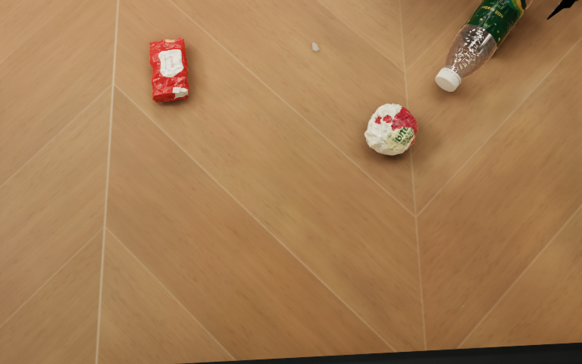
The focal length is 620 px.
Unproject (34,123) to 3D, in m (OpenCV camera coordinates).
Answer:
(-0.350, -0.080, 0.844)

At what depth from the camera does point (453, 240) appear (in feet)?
2.549

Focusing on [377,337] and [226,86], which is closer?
[377,337]

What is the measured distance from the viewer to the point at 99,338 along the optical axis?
0.764 m

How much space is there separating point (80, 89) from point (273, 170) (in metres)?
0.293

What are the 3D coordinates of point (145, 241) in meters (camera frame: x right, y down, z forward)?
(-0.186, 0.076, 0.794)

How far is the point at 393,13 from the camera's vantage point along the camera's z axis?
2.835 ft

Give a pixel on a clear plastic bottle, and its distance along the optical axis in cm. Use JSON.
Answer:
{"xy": [486, 42], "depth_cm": 79.1}

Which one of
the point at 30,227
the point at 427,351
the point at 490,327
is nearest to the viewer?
the point at 427,351

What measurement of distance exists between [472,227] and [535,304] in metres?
0.118

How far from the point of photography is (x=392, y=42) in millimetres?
852

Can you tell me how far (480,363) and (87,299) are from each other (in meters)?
0.474

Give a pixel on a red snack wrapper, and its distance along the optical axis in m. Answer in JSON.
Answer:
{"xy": [167, 65], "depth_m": 0.825}

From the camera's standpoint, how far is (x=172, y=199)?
80.7cm

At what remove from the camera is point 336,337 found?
75.2cm

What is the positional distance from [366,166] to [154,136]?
285 millimetres

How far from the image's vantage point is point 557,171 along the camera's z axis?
2.607 ft

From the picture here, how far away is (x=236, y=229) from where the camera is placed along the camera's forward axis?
793 millimetres

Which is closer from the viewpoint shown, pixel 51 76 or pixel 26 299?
pixel 26 299
